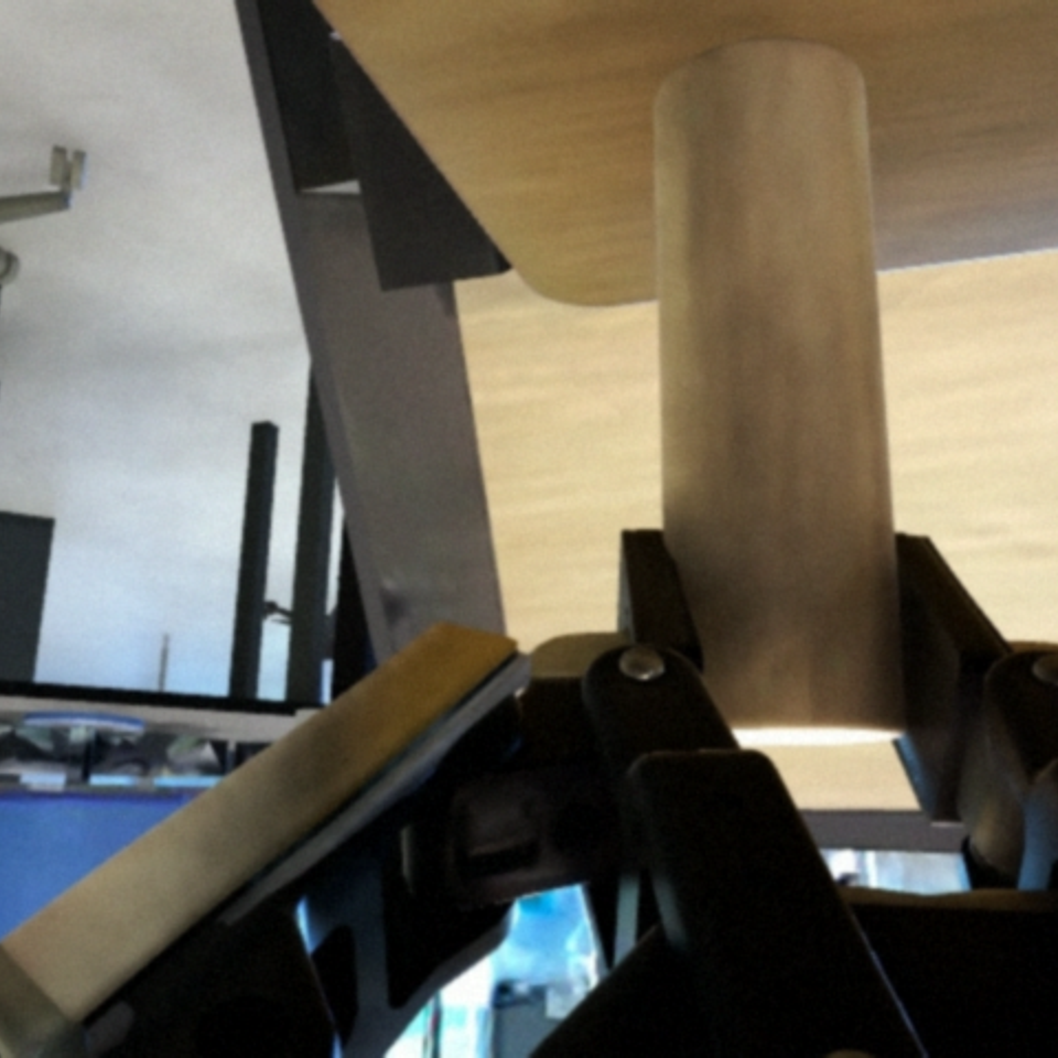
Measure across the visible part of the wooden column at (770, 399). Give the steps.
True size ≈ 9.1 cm
Endpoints: (746, 39), (793, 744)
Size in the image = √((793 − 746)² + (744 − 39)²) = 707 px
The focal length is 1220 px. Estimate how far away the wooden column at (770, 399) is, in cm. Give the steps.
Distance = focal length × true size / size in the image = 1220 × 9.1 / 707 = 15.7 cm
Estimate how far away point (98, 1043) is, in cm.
7.6
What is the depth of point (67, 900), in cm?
8.2
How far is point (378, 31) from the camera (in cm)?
20.0
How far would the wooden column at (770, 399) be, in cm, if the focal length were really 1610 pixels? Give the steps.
Distance = focal length × true size / size in the image = 1610 × 9.1 / 707 = 20.7 cm
